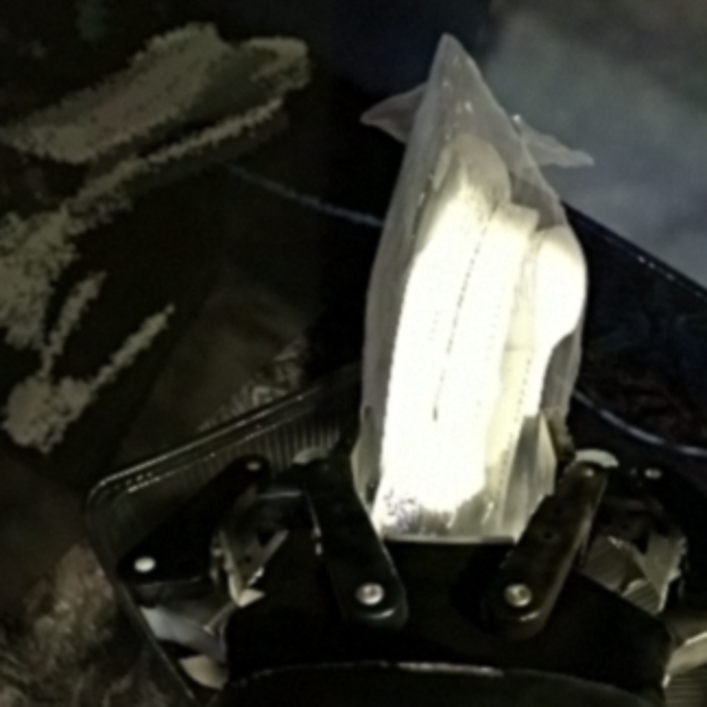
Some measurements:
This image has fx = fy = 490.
Query: What's the z-distance of pixel 243,206 from the camera, in centimeters? Answer in JSON.
Result: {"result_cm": 19.7}
Query: Work out how far pixel 315,358 is from the camera's viewpoint. (in centimeters) Answer in JSON.
Result: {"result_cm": 37.5}
Query: Pixel 304,409 is less than 10 cm from camera, true? Answer in JSON.
Result: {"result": false}
Query: Work out which of pixel 118,101 and pixel 337,193 is closer to the camera. Answer in JSON.
Result: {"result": "pixel 118,101"}
Query: nearer the camera? pixel 57,540 or pixel 655,441
Answer in JSON.
Result: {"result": "pixel 57,540"}
